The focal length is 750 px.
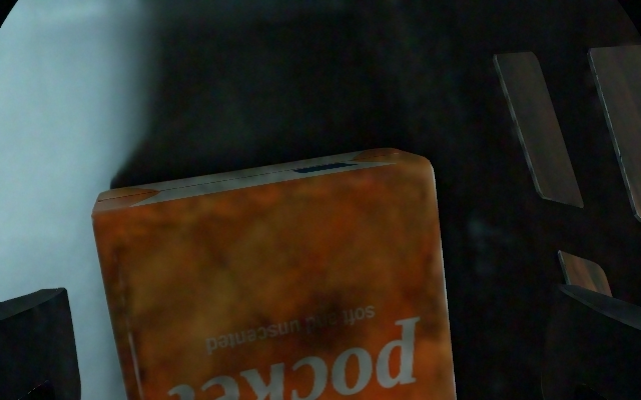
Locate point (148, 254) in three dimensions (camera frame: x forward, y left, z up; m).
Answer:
(0.107, 0.025, -0.008)

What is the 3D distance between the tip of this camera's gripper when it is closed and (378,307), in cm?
1.4

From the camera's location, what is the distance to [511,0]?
0.105m

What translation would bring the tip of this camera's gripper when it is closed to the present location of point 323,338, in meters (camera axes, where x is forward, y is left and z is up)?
(0.010, -0.001, -0.003)

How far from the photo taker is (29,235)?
128mm

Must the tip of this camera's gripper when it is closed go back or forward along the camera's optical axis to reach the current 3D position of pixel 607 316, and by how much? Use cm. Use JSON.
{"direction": "back", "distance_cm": 2.3}

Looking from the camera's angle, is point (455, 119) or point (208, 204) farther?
point (455, 119)

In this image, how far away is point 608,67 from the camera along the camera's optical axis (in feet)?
0.584

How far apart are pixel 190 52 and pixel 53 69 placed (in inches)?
0.90

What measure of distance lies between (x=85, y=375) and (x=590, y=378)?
0.291 feet

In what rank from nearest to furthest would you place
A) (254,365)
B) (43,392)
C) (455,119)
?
(43,392)
(254,365)
(455,119)

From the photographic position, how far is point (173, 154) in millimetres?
131

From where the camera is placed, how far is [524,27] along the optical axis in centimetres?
10.5

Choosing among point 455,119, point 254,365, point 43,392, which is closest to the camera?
point 43,392

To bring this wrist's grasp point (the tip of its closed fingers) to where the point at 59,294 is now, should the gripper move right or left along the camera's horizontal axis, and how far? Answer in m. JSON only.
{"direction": "left", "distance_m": 0.034}

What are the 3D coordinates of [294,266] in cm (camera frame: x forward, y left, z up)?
(11.3, 0.4, -1.0)

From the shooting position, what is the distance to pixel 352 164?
0.121 m

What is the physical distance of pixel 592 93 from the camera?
0.323 ft

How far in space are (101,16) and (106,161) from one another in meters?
0.024

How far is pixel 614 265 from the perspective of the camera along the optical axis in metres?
0.112

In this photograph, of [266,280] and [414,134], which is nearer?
[266,280]

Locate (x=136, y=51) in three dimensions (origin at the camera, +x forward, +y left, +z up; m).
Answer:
(0.126, 0.031, 0.025)

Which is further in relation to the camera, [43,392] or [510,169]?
[510,169]

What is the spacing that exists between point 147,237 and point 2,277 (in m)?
0.038

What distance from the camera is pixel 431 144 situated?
0.457 feet

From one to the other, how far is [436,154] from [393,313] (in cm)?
3.6

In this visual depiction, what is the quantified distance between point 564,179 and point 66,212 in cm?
11.6
